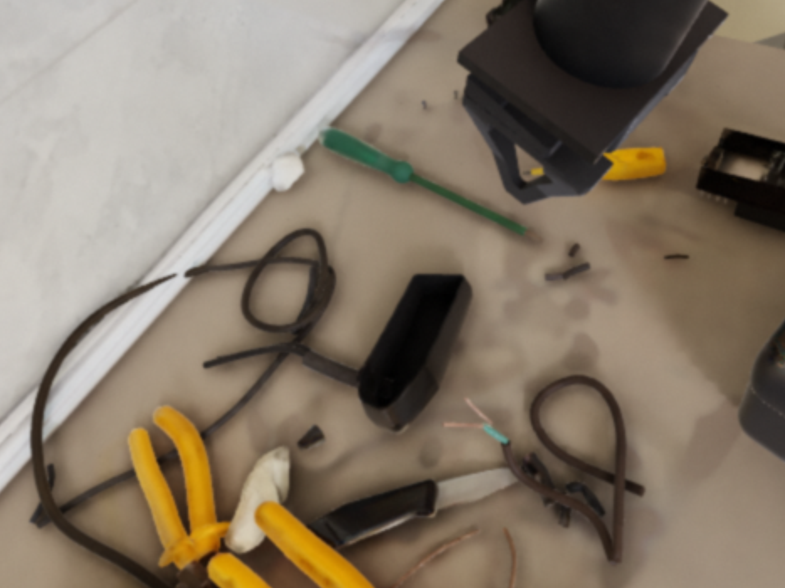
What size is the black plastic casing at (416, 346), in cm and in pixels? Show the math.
Physical span ~ 12.0 cm
Edges: (373, 424), (459, 273)
Apparent span = sqrt((459 - 373)**2 + (424 - 273)**2) = 174 px
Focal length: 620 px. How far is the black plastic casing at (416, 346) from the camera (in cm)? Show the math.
Depth = focal length * physical span / apparent span = 620 * 12.0 / 174 = 42.8 cm
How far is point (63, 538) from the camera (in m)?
0.41
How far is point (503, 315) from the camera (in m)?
0.45
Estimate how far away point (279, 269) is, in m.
0.51
